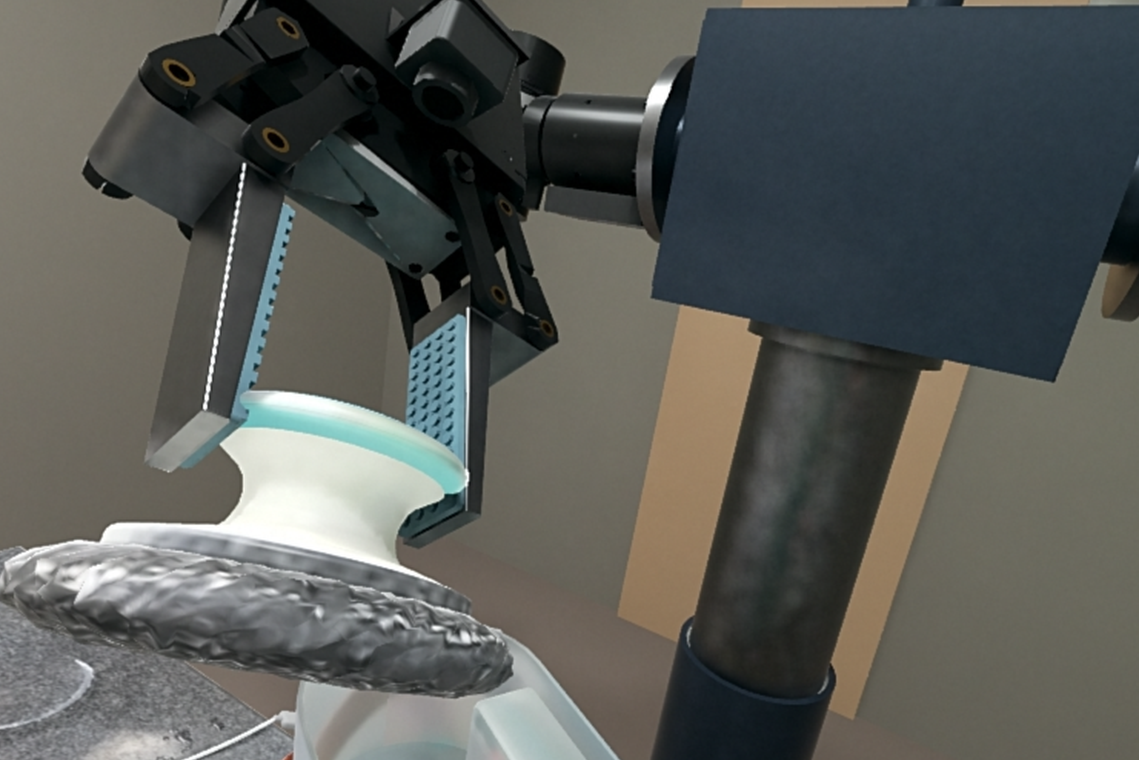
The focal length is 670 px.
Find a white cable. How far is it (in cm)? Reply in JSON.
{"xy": [285, 716], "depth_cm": 55.0}
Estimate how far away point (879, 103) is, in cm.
47.2
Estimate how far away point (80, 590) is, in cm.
9.0
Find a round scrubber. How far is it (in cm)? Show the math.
Pixel: (322, 514)
Opposite edges: (248, 672), (294, 394)
Apparent size = sqrt((294 - 248)^2 + (672 - 394)^2) = 282 px
Actual size ≈ 4.7 cm
Distance = focal length * actual size / apparent size = 670 * 4.7 / 282 = 11.2 cm
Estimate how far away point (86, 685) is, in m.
0.55
